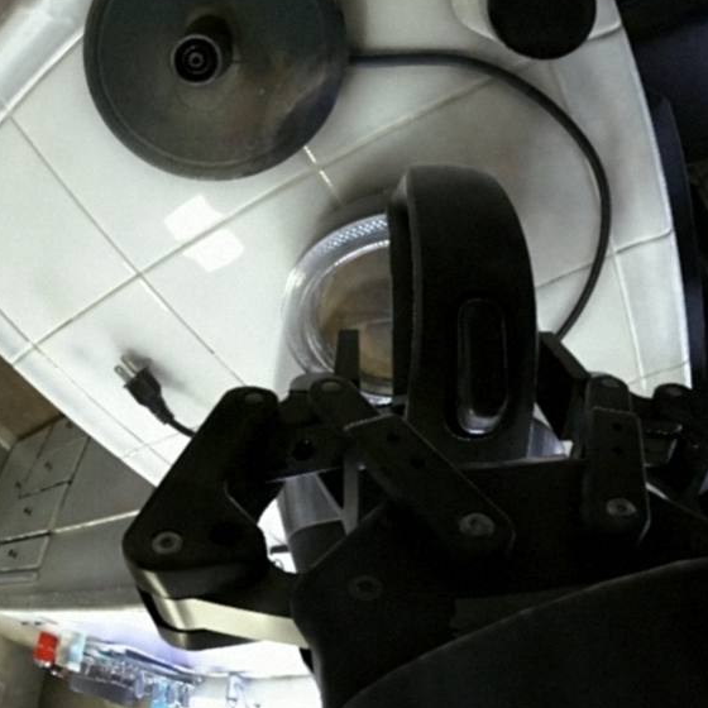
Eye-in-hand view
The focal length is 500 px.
**distance from camera to the black power cord @ <395, 58>?
A: 9 in
B: 44 in
C: 20 in**
A

**Point <497, 274> closer than point <201, 463>?
A: No
B: Yes**
A

**how much further back is point <611, 90> compared to point <616, 427>
A: 6 in
B: 10 in**
A

**Along the viewing direction, how far away is point <640, 10>?
A: 103 in
B: 51 in
C: 26 in**
C

**Any idea how far the black power cord @ <395, 58> is from point <611, 90>?
A: 25 in
B: 15 in
C: 9 in
D: 5 in**
D

